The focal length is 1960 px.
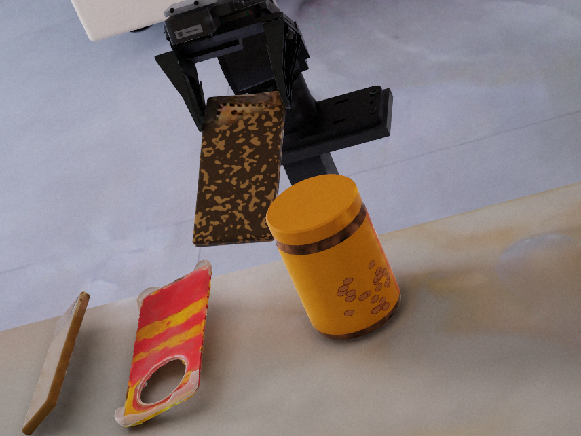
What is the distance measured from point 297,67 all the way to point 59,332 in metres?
0.460

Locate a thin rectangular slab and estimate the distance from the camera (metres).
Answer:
[48,384], 1.606 metres

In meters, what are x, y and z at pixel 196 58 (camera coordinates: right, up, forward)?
(-0.090, 0.154, 1.881)

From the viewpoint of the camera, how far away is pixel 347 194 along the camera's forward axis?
1.518 m

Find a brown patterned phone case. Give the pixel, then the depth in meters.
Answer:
(237,142), 1.829 meters

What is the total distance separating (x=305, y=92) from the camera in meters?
2.054

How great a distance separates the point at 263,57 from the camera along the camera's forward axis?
1.988 m

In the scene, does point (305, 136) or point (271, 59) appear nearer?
point (271, 59)

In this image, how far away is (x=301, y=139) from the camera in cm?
205.5

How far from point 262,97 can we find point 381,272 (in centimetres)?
35.5

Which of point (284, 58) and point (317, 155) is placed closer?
point (284, 58)

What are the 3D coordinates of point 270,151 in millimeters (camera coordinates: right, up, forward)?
(-19, 62, 1814)

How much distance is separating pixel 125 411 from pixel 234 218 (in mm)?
278

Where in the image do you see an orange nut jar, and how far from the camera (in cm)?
(365, 284), 153.2 cm

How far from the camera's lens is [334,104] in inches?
82.22

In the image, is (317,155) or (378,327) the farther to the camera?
(317,155)

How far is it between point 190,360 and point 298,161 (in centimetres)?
55.3

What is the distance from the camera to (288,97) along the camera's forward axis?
1834mm

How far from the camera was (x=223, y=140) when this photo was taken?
6.019 feet

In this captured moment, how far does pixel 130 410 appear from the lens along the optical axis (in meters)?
1.572
